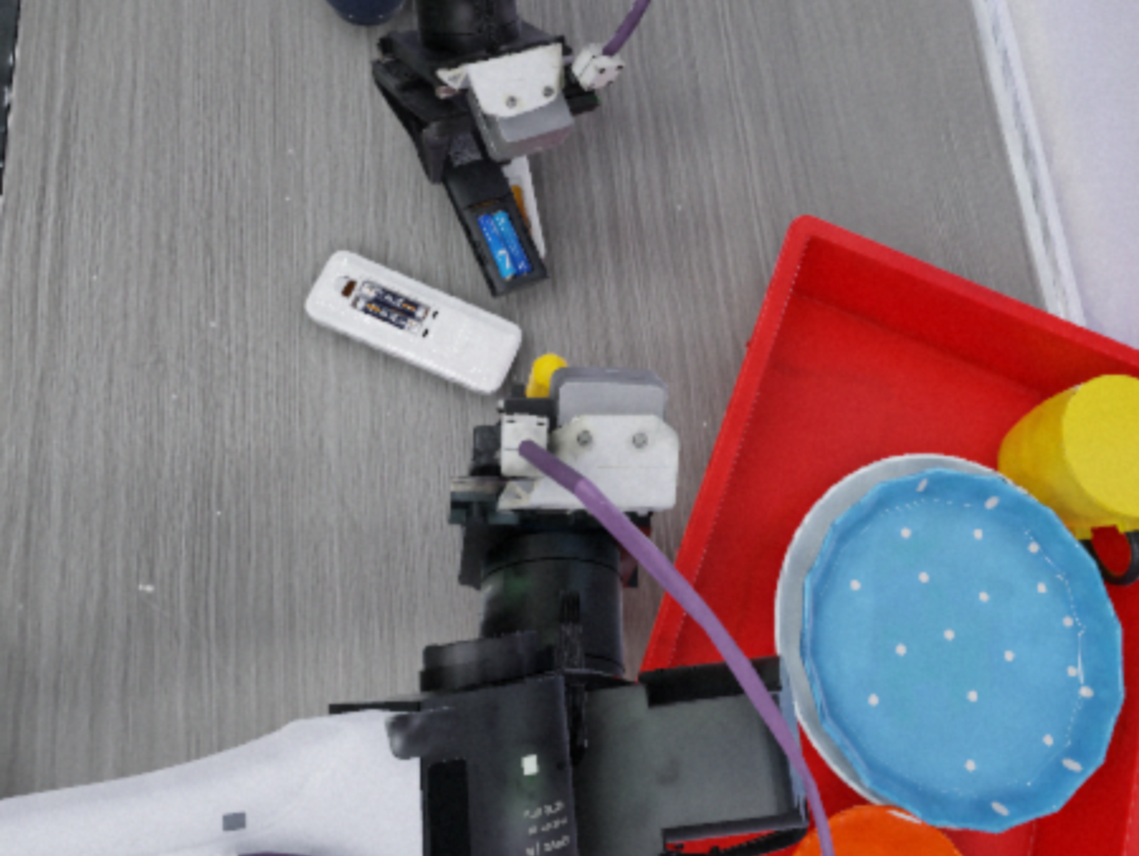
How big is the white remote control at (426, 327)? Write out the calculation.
Real span ≈ 13.2 cm
Edges: (316, 280), (510, 364)
Span in pixels = √((510 - 316)² + (364 - 280)²) = 211 px
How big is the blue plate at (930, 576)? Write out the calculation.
Real span ≈ 19.2 cm
Edges: (812, 694), (1113, 606)
Span in pixels = √((1113 - 812)² + (694 - 606)²) = 314 px
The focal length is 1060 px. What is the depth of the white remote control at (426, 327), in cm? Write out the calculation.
Distance from the camera = focal length × real span / span in pixels = 1060 × 13.2 / 211 = 66.3 cm
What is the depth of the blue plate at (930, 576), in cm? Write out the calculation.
Distance from the camera = focal length × real span / span in pixels = 1060 × 19.2 / 314 = 64.8 cm
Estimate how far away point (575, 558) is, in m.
0.413
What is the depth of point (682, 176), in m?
0.758
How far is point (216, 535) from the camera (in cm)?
62.1
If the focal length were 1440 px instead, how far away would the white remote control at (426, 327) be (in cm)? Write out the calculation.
Distance from the camera = focal length × real span / span in pixels = 1440 × 13.2 / 211 = 90.1 cm
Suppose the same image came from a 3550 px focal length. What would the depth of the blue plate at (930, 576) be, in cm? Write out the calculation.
Distance from the camera = focal length × real span / span in pixels = 3550 × 19.2 / 314 = 217.1 cm
